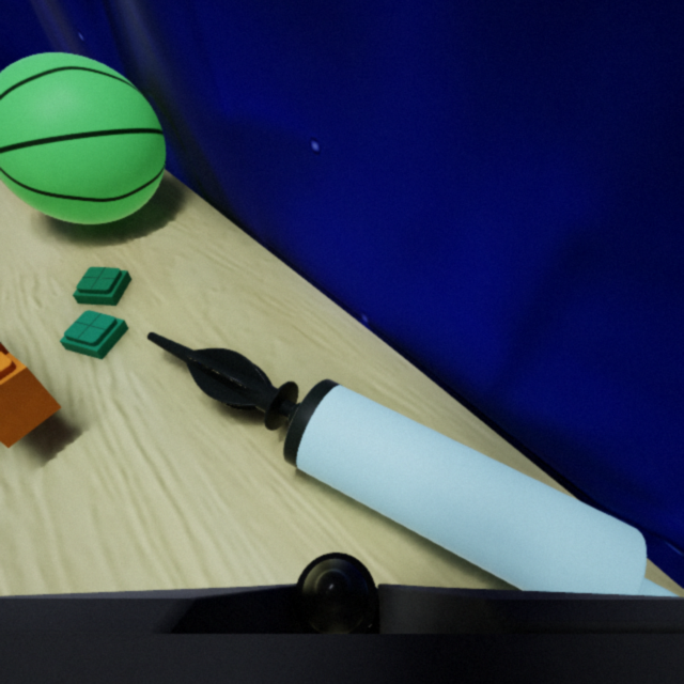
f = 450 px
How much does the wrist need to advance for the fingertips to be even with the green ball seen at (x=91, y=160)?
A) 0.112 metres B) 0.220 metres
B)
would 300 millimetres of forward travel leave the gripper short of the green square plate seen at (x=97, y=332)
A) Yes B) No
B)
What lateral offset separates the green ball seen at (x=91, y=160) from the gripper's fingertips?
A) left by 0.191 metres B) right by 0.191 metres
A)
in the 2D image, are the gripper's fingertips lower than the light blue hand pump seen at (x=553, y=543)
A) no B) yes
B)
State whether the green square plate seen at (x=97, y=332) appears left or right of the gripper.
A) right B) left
B)
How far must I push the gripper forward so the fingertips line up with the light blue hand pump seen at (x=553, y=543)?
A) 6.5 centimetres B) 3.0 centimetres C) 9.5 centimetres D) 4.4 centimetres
C)
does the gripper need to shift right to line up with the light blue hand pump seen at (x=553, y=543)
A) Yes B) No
A)
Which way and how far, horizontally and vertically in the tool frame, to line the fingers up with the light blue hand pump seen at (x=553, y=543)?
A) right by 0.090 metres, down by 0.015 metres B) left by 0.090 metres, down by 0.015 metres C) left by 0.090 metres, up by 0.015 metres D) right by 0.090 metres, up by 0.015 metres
A)
